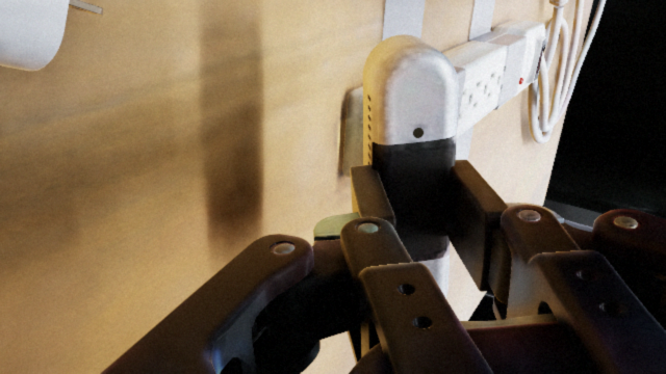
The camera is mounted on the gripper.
| the duct tape located at (479, 26) depth estimate | 38.5 centimetres |
| in-plane offset from the tool axis to the duct tape located at (479, 26) | 9.7 centimetres to the right, then 1.5 centimetres up |
